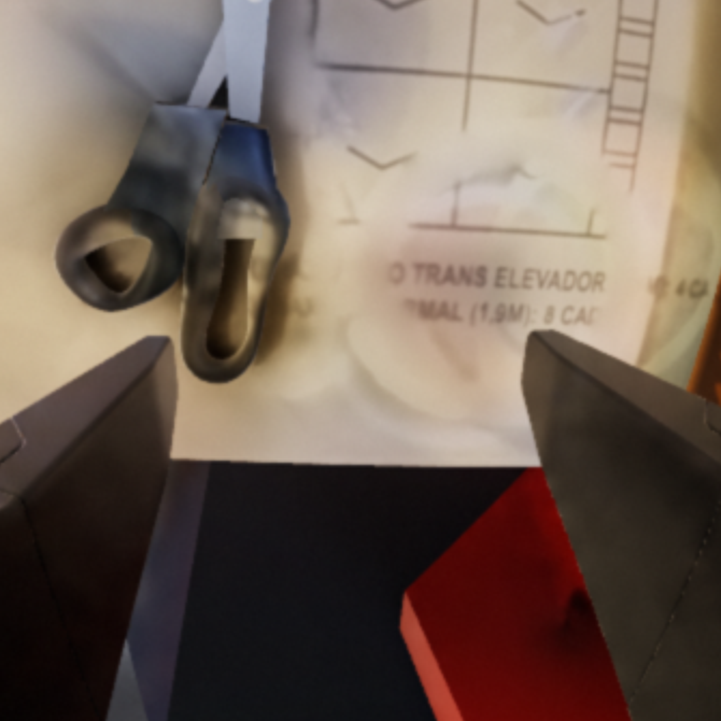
Input: Please report the distance between the lens and point (397,130). Tell me briefly.
Output: It's roughly 20.9 centimetres from the lens.
Input: Estimate the camera's range to the scissors seen at (188,209). Tell me briefly.
Output: 20.6 centimetres, roughly.
Input: Is point (489,283) more distant from the camera than 10 centimetres? True or false?
Output: true
